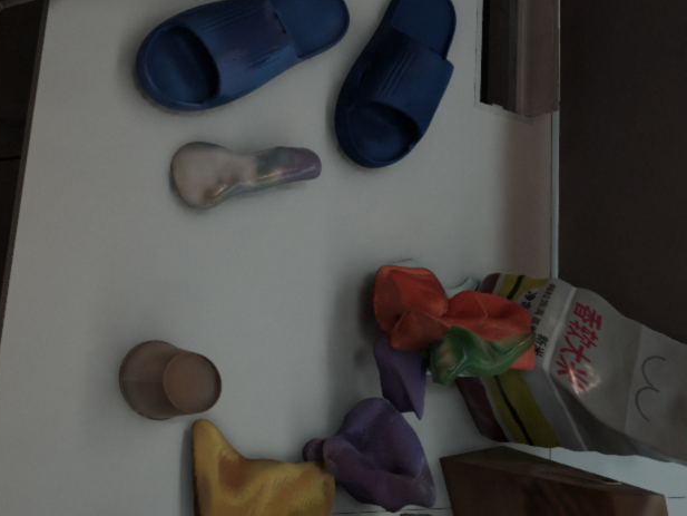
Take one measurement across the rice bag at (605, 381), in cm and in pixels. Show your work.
Physical size ≈ 15.7 cm
Opposite edges: (589, 451), (621, 314)
Size in pixels = √((621 - 589)² + (451 - 314)²) = 141 px
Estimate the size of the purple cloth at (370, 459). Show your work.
Physical size ≈ 11.1 cm
Opposite edges: (342, 423), (405, 505)
Size in pixels = √((405 - 342)² + (505 - 423)²) = 103 px
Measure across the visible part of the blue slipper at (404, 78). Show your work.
Physical size ≈ 11.0 cm
Opposite edges: (359, 55), (441, 97)
Size in pixels = √((441 - 359)² + (97 - 55)²) = 92 px
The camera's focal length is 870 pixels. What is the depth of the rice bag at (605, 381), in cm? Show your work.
Distance = focal length × physical size / size in pixels = 870 × 15.7 / 141 = 96.9 cm
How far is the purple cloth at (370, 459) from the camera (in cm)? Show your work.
Distance = focal length × physical size / size in pixels = 870 × 11.1 / 103 = 93.8 cm
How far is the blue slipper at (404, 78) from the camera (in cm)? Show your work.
Distance = focal length × physical size / size in pixels = 870 × 11.0 / 92 = 104.0 cm
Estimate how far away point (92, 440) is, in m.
0.800
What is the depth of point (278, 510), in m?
0.865
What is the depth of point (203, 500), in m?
0.829
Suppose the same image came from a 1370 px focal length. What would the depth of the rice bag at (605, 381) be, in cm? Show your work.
Distance = focal length × physical size / size in pixels = 1370 × 15.7 / 141 = 152.5 cm
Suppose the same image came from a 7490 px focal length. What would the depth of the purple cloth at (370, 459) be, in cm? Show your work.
Distance = focal length × physical size / size in pixels = 7490 × 11.1 / 103 = 807.2 cm
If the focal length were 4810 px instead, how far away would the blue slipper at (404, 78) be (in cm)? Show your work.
Distance = focal length × physical size / size in pixels = 4810 × 11.0 / 92 = 575.1 cm
